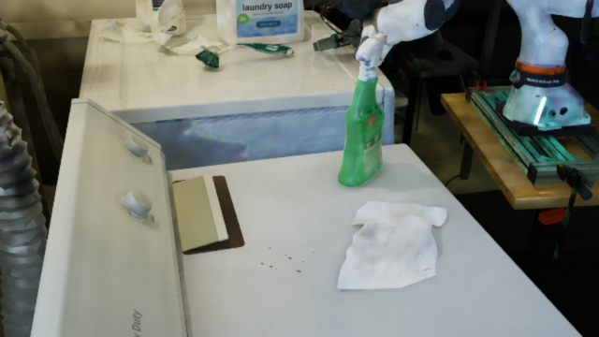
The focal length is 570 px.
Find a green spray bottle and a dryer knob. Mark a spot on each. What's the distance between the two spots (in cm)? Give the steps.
Green spray bottle: pixel (361, 141), depth ≈ 103.2 cm
Dryer knob: pixel (138, 146), depth ≈ 95.4 cm
Offset in the image plane ≈ 37.9 cm
Depth offset = 103.2 − 95.4 = 7.8 cm
Straight-line distance = √(offset in the image plane² + depth offset²) = √(37.9² + 7.8²) = 38.7 cm
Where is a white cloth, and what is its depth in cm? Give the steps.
Pixel: (390, 255)
Edge pixels: (352, 242), (437, 255)
Size in the image = √((437 − 352)² + (255 − 242)²) = 86 px
Actual size ≈ 13.2 cm
Distance = focal length × actual size / size in the image = 570 × 13.2 / 86 = 87.5 cm
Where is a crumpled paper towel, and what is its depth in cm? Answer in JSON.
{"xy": [164, 21], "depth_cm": 146.3}
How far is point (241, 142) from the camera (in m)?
1.235
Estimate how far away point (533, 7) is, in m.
1.399
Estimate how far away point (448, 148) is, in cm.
323.5
